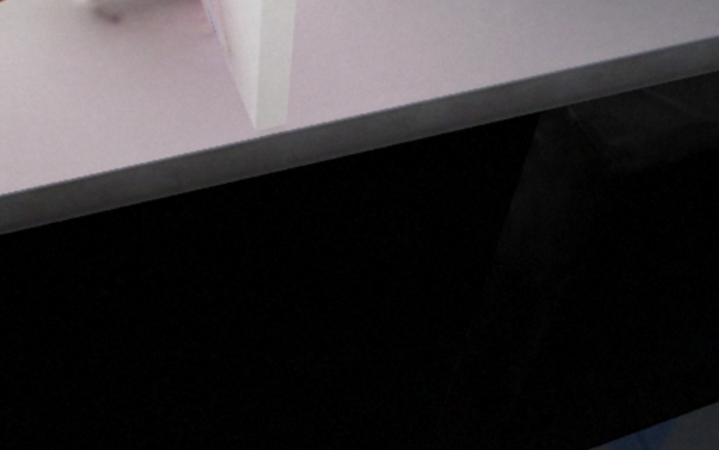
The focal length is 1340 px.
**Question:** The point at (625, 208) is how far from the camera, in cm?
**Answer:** 102.3 centimetres.

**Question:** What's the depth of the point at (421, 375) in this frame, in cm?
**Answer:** 117.9 centimetres.

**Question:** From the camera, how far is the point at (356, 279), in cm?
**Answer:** 101.5 centimetres.

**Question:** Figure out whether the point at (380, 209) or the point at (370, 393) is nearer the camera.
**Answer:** The point at (380, 209).

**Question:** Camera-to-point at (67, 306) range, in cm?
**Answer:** 91.6 centimetres.

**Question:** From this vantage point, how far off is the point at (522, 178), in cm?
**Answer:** 111.2 centimetres.

